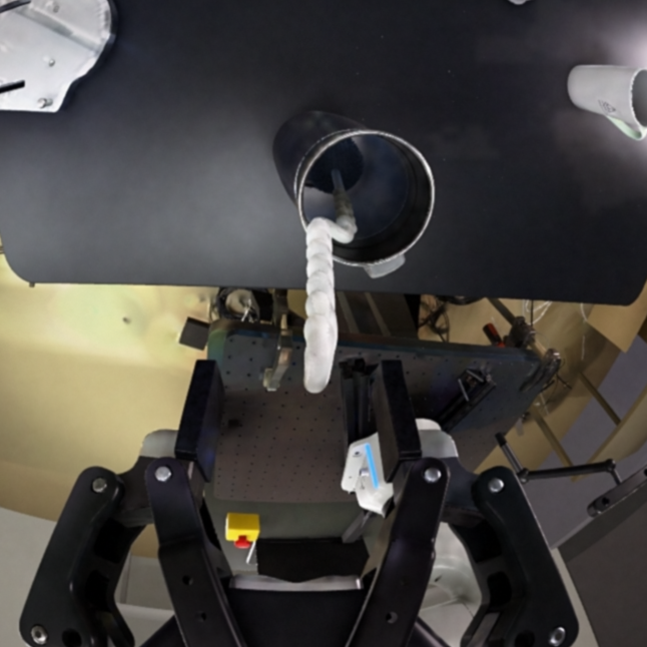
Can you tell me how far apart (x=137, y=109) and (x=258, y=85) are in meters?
0.142

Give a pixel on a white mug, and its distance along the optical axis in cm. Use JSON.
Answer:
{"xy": [609, 86], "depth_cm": 27.8}

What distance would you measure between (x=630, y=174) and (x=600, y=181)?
10.1cm

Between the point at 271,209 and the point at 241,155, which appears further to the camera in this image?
the point at 271,209

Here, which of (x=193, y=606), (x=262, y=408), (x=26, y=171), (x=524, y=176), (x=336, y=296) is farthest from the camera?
(x=336, y=296)

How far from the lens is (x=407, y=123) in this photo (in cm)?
37.4

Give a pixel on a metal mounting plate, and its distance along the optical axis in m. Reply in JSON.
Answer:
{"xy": [39, 32], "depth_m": 0.205}

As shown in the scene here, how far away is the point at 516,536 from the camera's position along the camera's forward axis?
71 mm

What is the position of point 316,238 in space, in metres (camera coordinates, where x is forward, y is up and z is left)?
(0.171, 0.042, 0.003)

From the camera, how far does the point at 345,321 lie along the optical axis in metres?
1.051

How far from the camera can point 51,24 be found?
20.5 cm

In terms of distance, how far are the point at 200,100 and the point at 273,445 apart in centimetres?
54.6

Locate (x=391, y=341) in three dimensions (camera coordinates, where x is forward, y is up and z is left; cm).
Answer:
(53.5, -2.7, -10.3)

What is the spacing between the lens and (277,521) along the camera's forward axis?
842 millimetres

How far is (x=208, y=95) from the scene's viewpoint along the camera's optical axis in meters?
0.321

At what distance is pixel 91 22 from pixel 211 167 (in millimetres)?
235

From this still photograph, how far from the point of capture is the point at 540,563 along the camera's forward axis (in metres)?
0.064

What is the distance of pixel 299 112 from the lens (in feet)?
1.150

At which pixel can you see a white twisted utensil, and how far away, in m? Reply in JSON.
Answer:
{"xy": [322, 330], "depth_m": 0.124}

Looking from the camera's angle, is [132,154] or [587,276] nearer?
[132,154]
